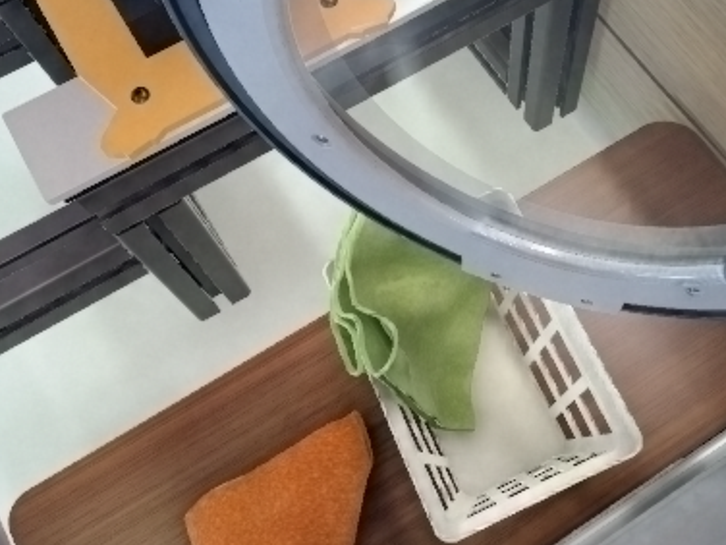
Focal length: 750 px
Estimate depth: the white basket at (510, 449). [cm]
37.8 cm
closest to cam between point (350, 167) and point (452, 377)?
Point (350, 167)
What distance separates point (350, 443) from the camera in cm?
37.6 cm
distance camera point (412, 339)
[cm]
36.5 cm
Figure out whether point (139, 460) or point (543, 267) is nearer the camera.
Point (543, 267)
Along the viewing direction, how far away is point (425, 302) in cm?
36.8 cm
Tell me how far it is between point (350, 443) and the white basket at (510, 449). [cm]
8.2 cm
